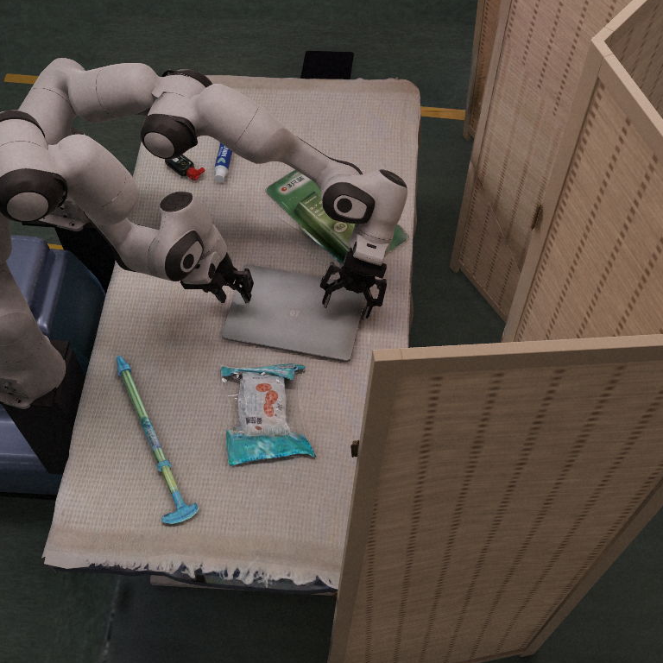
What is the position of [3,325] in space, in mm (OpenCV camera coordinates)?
(-616, -12, 1714)

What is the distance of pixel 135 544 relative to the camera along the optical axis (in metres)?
1.870

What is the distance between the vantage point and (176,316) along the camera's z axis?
7.086 ft

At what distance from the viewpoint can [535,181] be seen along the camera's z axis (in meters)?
2.414

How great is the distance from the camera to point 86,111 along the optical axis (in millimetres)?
1949

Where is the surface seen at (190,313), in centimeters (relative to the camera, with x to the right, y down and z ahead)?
(-33.3, -4.2, 216.4)

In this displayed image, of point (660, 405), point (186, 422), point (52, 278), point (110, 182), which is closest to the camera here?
point (660, 405)

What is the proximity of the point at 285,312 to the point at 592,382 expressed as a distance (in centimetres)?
116.9

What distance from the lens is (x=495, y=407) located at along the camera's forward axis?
1098mm

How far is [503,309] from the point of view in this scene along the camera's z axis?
9.562 ft

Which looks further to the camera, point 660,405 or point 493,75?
point 493,75

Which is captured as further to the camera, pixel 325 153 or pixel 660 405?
pixel 325 153

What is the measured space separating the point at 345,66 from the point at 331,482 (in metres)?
2.147

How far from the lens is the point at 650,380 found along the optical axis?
1.062 meters

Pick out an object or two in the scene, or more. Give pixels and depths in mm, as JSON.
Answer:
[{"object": "folding screen", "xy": [585, 291], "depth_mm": 1454}]

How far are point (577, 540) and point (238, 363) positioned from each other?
2.818ft

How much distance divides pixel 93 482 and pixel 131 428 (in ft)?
0.468

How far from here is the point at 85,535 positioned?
1880 millimetres
